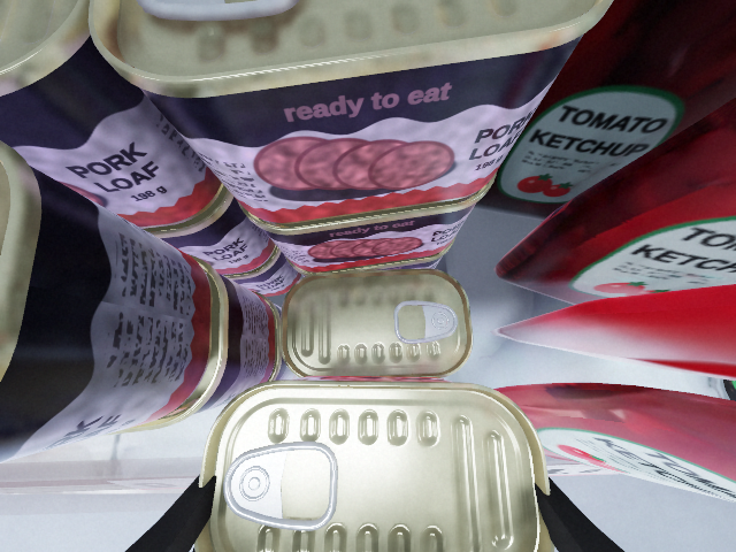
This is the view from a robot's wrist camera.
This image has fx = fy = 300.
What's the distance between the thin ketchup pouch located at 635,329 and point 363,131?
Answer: 8.8 cm
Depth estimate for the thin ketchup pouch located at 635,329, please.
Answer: 8.2 cm
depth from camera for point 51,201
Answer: 5.1 cm
